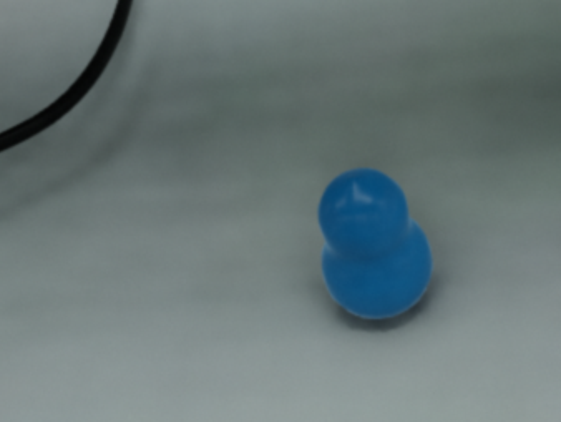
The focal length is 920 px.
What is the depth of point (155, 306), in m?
0.227
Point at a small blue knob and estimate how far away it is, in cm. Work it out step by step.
Pixel: (372, 230)
Endpoints: (334, 177), (401, 312)
Size in pixels = sqrt((401 - 334)^2 + (312 - 177)^2) = 151 px
Actual size ≈ 3.3 cm
Depth = focal length * actual size / size in pixels = 920 * 3.3 / 151 = 20.1 cm
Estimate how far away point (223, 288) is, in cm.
22.5
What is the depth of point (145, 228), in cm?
24.6
